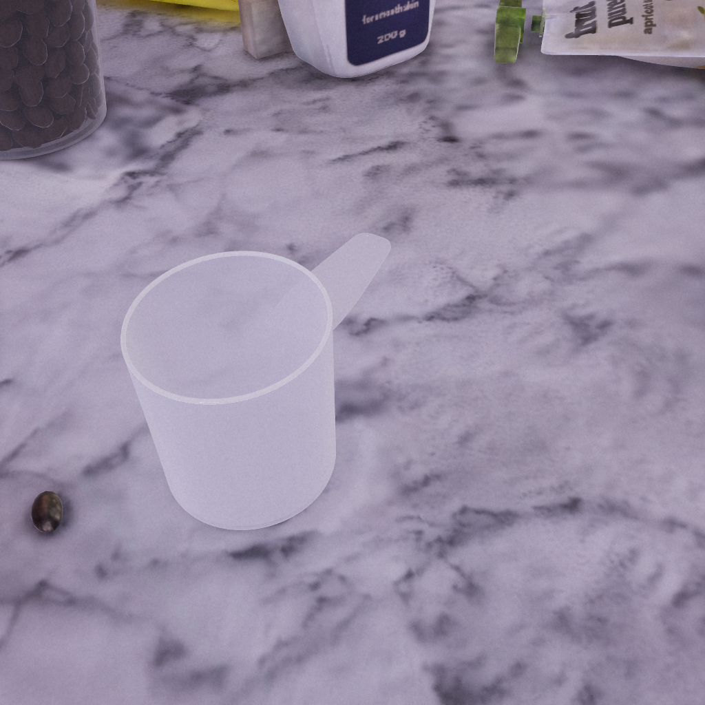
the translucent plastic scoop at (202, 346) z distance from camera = 213 mm.
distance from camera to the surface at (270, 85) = 363 mm.
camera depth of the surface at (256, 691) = 173 mm.
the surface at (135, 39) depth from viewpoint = 401 mm.
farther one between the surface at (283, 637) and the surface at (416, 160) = The surface at (416, 160).
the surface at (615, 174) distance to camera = 305 mm.
